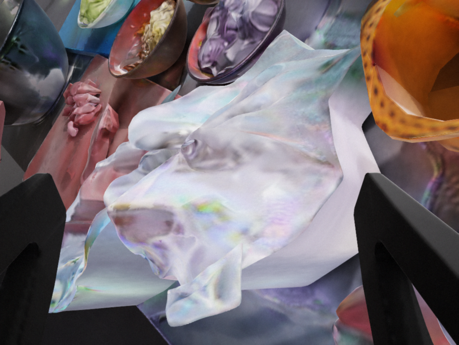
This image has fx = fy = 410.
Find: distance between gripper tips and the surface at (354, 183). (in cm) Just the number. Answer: 25.6
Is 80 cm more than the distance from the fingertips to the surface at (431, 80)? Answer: yes
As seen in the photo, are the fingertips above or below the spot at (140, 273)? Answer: above
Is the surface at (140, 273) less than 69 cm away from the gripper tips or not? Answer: yes
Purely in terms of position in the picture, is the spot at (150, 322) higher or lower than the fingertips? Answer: lower
